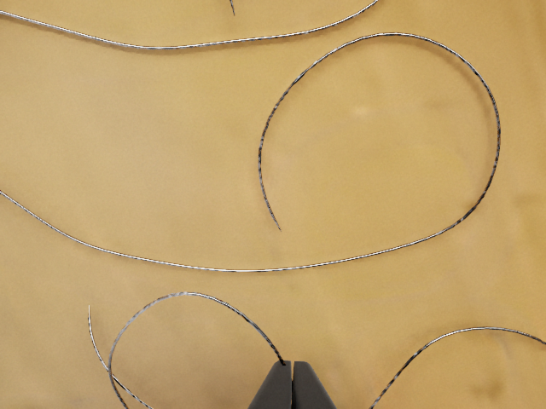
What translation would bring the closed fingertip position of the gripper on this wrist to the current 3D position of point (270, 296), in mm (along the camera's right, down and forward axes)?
(-4, -15, 22)

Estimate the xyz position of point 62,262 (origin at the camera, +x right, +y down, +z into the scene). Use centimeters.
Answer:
(-5.2, 1.4, 13.4)

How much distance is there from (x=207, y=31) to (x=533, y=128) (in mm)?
73

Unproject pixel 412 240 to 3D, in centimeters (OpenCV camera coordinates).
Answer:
(3.3, 0.9, 12.9)

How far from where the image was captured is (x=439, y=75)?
4.47 inches

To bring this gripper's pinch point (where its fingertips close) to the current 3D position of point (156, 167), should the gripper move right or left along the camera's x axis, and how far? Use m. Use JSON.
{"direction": "left", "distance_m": 0.031}

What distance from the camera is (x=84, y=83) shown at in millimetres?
116

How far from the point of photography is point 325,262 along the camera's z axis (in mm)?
132

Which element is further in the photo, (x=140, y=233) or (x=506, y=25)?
(x=140, y=233)

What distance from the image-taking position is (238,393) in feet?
0.489

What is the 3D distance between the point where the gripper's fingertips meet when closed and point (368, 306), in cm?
3.3

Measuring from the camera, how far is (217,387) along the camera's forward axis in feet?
0.487

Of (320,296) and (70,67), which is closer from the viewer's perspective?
(70,67)

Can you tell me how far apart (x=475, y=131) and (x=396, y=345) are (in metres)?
0.059

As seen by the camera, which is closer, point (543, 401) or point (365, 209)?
point (365, 209)

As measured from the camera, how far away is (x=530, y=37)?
110mm

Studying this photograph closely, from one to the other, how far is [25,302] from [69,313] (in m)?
0.012

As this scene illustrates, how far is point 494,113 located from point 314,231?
0.048 metres

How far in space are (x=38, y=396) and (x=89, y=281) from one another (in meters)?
0.043

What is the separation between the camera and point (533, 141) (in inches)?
4.67

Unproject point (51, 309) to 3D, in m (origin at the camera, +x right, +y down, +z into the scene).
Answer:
(-0.057, 0.027, 0.140)

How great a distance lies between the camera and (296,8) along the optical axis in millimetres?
109

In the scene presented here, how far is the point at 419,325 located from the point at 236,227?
0.054 metres

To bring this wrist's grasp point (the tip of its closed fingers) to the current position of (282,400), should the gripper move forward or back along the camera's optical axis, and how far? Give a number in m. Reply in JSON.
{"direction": "back", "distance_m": 0.025}

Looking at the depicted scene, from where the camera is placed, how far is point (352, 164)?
122mm
